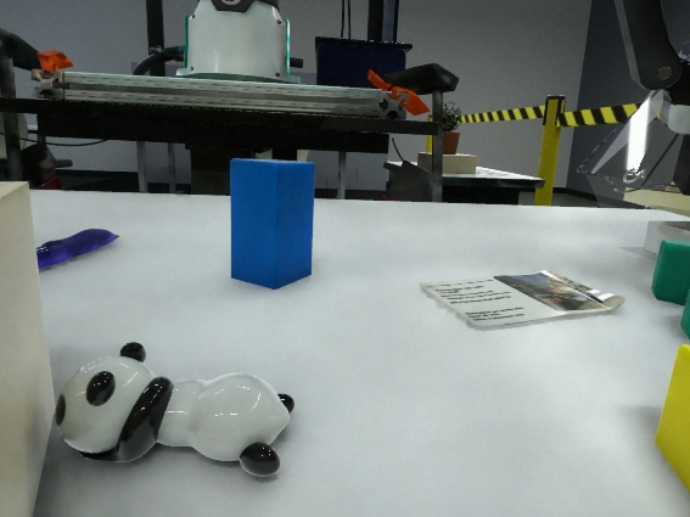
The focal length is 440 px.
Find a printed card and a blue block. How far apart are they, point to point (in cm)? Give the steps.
Printed card: at (499, 291), depth ≈ 21.9 cm
Blue block: at (262, 223), depth ≈ 20.8 cm
Difference in the image plane ≈ 12.1 cm
Depth difference = 21.9 - 20.8 = 1.1 cm
Total distance = √(difference in the image plane² + depth difference²) = √(12.1² + 1.1²) = 12.1 cm
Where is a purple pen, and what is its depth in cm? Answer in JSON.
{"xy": [79, 241], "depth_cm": 24.8}
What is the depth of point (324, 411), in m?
0.122
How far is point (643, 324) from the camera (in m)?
0.192
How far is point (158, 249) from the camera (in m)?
0.271
